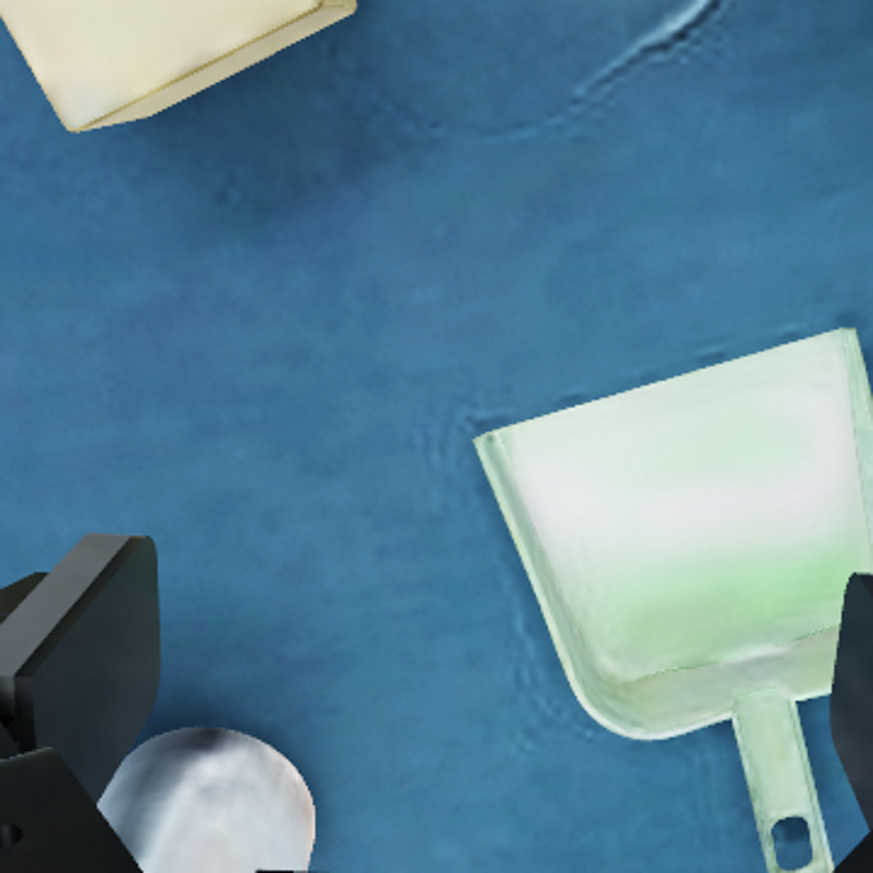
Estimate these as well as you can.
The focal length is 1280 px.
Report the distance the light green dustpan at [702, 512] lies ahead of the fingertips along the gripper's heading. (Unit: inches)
Still 10 in.
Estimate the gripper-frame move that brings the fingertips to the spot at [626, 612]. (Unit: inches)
The fingertips will meet the spot at [626, 612] after a gripper-frame move of 1 in right, 5 in down and 10 in forward.
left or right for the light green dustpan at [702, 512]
From what I can see, right.
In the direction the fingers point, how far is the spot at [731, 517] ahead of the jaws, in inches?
Roughly 10 in.
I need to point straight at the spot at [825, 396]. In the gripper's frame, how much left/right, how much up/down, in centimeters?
The in-plane displacement from the gripper axis to the spot at [825, 396] amounts to 10 cm right and 4 cm down.
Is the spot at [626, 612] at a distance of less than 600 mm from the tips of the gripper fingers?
yes
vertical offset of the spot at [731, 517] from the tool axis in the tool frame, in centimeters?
The gripper's vertical error to the spot at [731, 517], expressed in its own frame, is 8 cm down.
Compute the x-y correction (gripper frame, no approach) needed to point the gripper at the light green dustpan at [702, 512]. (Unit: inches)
Move the gripper 2 in right and 3 in down.
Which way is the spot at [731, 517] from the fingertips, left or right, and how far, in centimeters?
Looks like 7 cm right.
